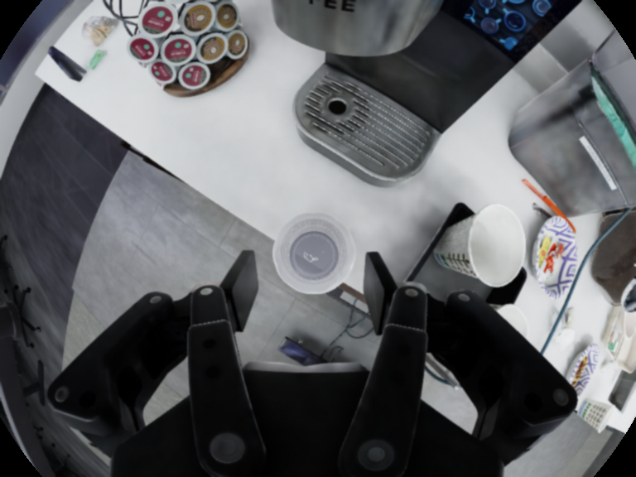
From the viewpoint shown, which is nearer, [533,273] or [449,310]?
[449,310]

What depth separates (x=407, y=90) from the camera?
272 mm

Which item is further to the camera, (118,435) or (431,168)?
(431,168)

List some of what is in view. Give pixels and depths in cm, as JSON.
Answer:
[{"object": "paper cup", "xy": [492, 250], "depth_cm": 27.5}, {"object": "drip tray", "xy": [404, 149], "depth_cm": 30.4}, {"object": "patterned bowl", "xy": [561, 279], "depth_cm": 31.7}]

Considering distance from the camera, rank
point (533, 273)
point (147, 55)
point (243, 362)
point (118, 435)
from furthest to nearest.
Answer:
point (243, 362), point (533, 273), point (147, 55), point (118, 435)

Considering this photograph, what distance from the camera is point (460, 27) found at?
0.144 metres

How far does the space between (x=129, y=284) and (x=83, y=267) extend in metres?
0.492

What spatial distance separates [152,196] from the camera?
1.193 m

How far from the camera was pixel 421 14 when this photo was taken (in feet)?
0.342

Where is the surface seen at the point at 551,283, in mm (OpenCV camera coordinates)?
(449, 87, 328)

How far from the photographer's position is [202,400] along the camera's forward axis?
0.038m

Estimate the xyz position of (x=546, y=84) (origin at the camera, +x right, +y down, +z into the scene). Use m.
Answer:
(0.518, -0.347, 0.319)

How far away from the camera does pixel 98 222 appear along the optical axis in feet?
3.880

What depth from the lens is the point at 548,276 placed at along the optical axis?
0.336m

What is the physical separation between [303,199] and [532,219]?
0.415m

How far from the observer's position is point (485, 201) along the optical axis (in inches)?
13.47

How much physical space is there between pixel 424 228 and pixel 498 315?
0.294 metres

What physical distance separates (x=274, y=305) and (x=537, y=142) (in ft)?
3.825
